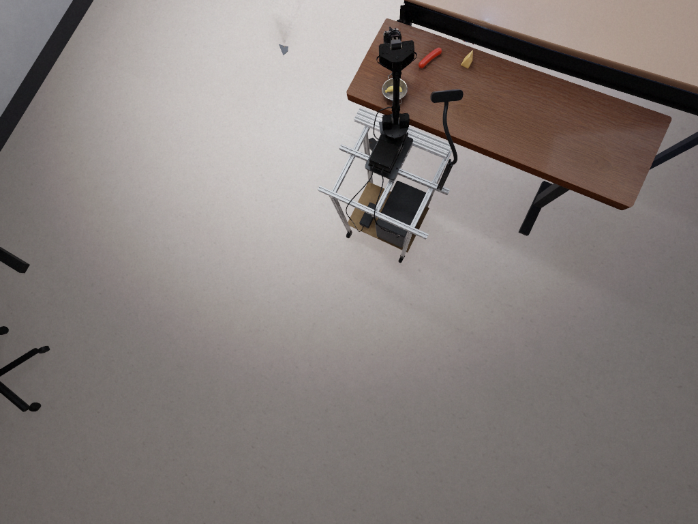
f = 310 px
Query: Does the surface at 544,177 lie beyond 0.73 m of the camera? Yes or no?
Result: Yes.
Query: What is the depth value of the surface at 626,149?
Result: 1.19 m.
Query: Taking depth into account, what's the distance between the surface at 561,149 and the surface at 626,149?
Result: 0.23 m.
